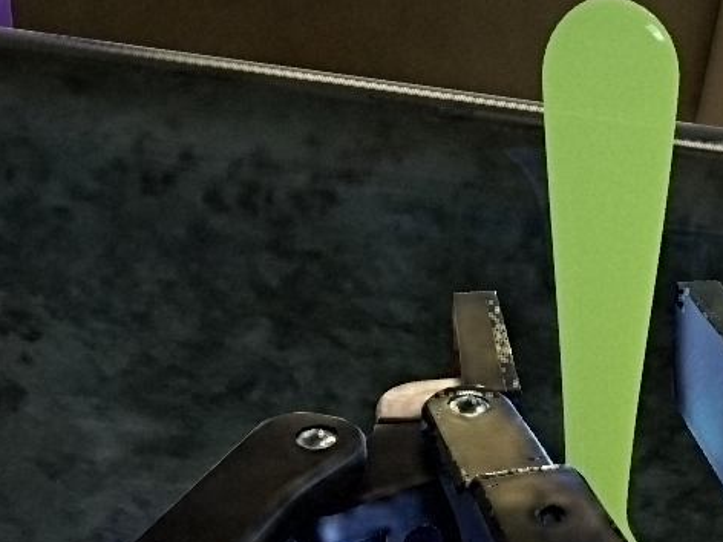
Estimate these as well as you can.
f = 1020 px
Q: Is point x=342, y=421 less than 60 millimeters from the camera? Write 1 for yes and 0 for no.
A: 0
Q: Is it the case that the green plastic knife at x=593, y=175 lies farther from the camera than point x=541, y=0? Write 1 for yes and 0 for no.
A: 0
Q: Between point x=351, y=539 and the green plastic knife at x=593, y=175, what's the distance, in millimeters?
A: 73 millimeters.
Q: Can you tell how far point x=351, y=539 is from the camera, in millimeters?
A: 117 millimeters.
